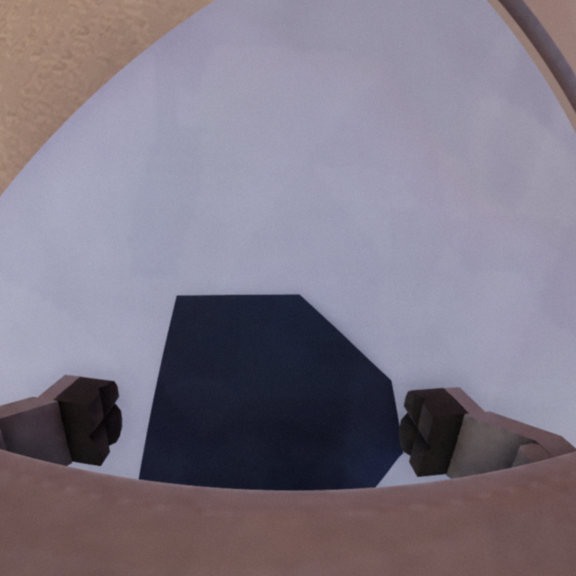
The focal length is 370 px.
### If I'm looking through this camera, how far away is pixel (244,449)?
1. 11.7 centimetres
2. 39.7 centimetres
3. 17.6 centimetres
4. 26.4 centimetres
1

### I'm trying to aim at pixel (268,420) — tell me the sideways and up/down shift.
0.2 centimetres right, then 1.4 centimetres down.

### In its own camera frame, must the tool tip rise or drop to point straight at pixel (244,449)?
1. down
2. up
1

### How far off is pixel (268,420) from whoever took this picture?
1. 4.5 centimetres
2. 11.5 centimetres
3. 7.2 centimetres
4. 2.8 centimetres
2

